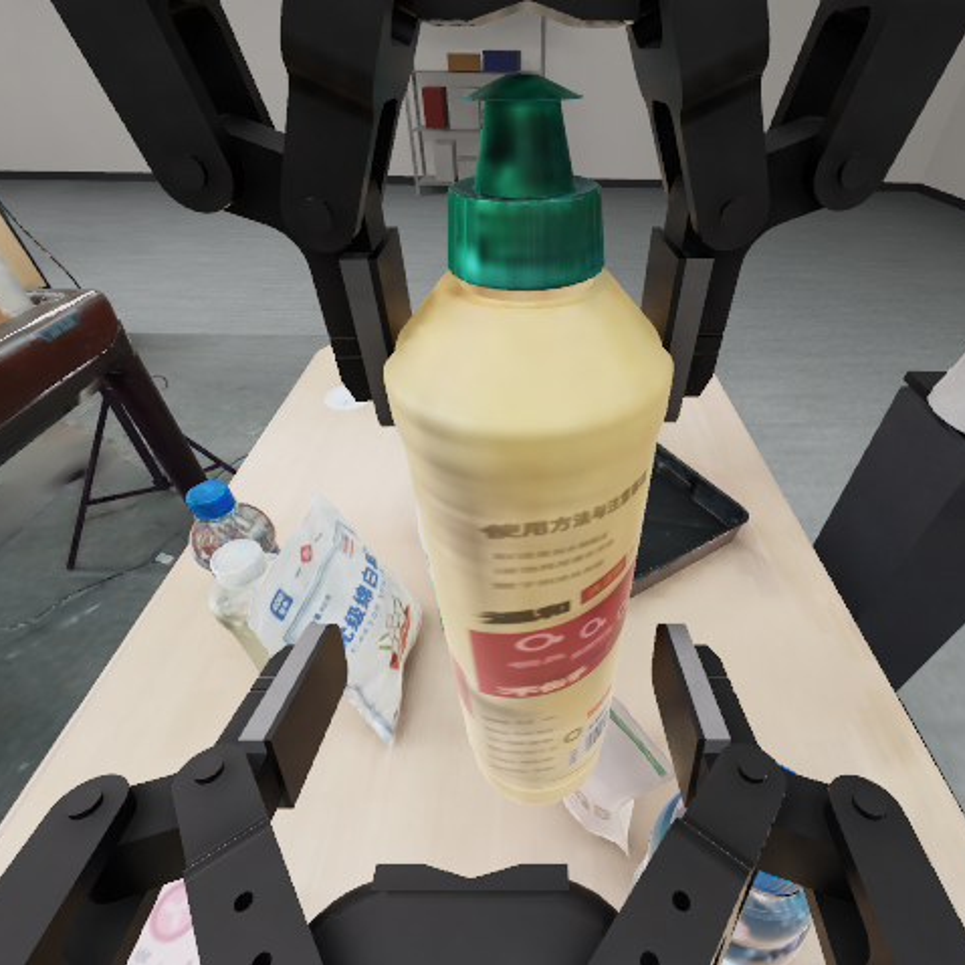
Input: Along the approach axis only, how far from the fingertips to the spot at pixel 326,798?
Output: 12.5 cm
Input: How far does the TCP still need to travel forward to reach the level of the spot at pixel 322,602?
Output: 16.6 cm
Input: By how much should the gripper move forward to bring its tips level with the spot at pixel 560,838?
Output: 10.2 cm
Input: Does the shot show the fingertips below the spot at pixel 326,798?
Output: no
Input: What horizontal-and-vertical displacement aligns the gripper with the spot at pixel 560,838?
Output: right by 2.7 cm and down by 27.8 cm
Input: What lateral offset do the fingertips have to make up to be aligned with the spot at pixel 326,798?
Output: left by 14.5 cm
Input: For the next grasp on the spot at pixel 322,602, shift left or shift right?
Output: left
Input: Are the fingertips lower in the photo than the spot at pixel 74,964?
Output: no
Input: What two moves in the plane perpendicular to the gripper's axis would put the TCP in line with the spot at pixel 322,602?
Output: left by 13.7 cm and down by 12.2 cm
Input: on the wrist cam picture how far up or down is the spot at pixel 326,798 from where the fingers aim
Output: down by 26.9 cm
